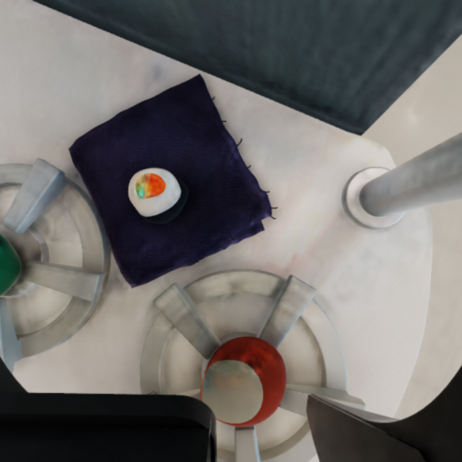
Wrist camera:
### How far ahead along the tool axis is the sushi roll from the TCP? (in centimeters) No need to be exact.
Around 5 cm forward.

### To get my fingers lined up with the purple cloth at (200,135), which way and how far do I move sideways? (in centimeters) No need to be exact.
About 2 cm left, I think.

### Say the move that gets the fingers lined up with the sushi roll. (in centimeters) No need to be exact.
Shift 4 cm left and 9 cm up.

### For alignment with the point at (106,275), what lateral step should the arm take? (in centimeters) No need to be exact.
9 cm left or so.

### Give the distance from the end effector fingertips to the point at (235,25). (in centimeters) No need to be exact.
It measures 19 cm.

### how far in front of the tool tip is the purple cloth, along the approach
(in centimeters) No need to be exact.
About 10 cm.

### Compute the lateral displacement of the point at (42,261) from the center of the fingertips. (in centimeters) No need to be exact.
Just about 13 cm left.

